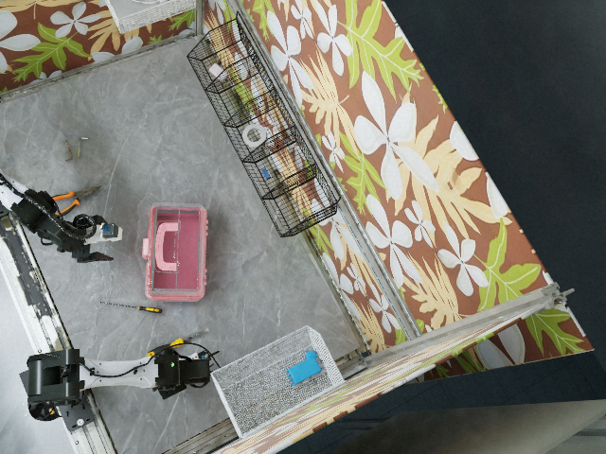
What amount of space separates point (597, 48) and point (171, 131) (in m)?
1.41

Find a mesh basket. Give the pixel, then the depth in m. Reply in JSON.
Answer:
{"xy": [336, 382], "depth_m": 1.443}

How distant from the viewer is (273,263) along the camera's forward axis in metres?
1.81

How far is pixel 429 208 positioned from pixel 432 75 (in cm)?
197.9

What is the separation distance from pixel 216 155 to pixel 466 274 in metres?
0.99

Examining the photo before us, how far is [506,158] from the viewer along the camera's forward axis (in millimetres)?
2713

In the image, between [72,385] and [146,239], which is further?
[146,239]

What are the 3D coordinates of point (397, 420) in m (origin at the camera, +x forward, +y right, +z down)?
(1.691, 0.257, 0.527)

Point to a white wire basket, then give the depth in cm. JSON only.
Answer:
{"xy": [138, 15], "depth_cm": 162.0}

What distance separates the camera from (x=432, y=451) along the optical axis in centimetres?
113.6

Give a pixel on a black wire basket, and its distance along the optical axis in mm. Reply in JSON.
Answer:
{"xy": [324, 216], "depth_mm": 1531}

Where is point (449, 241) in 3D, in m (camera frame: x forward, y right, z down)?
(1.130, 0.266, 0.027)

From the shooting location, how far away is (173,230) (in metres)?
1.66

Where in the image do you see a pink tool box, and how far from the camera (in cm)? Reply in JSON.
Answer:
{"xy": [179, 241], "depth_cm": 165.5}

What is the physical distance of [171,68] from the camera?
1.95m

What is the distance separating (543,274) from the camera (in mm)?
917

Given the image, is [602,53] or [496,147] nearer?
[602,53]

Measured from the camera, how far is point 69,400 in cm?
147.8

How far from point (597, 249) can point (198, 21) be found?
5.643ft

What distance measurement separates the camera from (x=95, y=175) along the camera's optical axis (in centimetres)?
180.4

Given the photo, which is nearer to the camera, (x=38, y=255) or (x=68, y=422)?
(x=68, y=422)
